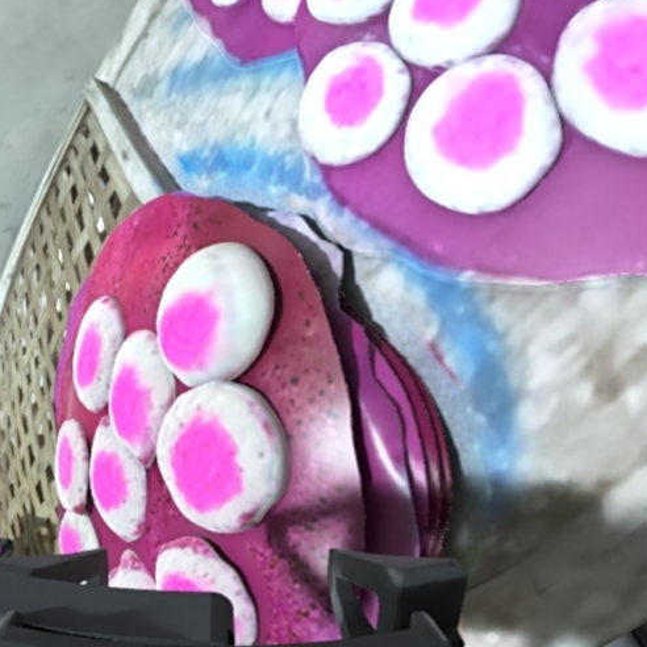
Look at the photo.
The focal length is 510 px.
Q: Is distance camera to the disc at (370, 97) smaller than 5.5 inches?
A: no
Q: Of the surface at (303, 137) and the tan woven tray at (130, 149), which sits deeper in the scene?
A: tan woven tray at (130, 149)
Q: 11 inches — is the cracker at (506, 115) closer than that to the camera?
A: yes
